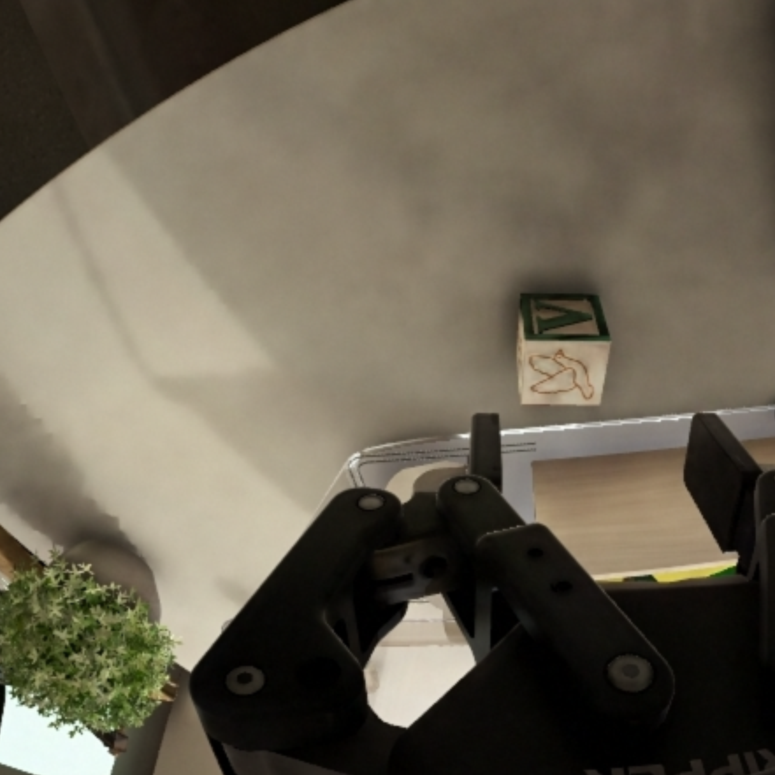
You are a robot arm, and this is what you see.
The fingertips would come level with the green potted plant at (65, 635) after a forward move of 49 mm.
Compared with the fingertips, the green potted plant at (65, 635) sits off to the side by 255 mm left.
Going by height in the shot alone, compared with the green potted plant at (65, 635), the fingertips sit higher.
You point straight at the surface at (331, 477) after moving 104 mm left and 75 mm down.
